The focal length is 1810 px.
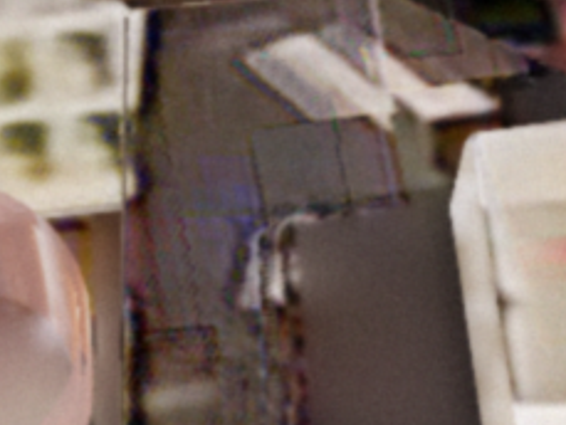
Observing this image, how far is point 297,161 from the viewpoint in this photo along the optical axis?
1.585ft

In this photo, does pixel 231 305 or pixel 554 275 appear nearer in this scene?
pixel 554 275

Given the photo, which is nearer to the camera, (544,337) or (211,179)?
(544,337)

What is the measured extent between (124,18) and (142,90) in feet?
0.076

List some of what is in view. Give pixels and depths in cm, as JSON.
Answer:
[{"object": "blister packs", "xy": [33, 102], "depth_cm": 49.2}]

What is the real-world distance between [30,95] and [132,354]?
8.0 centimetres

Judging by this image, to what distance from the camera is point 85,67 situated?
0.495 metres

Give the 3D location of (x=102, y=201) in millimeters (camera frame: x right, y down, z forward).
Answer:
(-48, -3, 483)

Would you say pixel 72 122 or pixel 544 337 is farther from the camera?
pixel 72 122

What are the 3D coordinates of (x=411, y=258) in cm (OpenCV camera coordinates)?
(3.3, 1.2, 47.4)

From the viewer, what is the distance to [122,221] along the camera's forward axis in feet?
1.573

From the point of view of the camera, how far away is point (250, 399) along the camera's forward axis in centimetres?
46.1

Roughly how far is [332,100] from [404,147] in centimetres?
2.3

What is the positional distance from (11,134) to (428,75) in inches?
4.51

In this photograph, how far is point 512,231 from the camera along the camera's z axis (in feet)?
1.394

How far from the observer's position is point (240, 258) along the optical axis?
1.555ft

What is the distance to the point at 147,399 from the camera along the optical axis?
46.1 centimetres

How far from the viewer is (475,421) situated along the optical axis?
458 millimetres
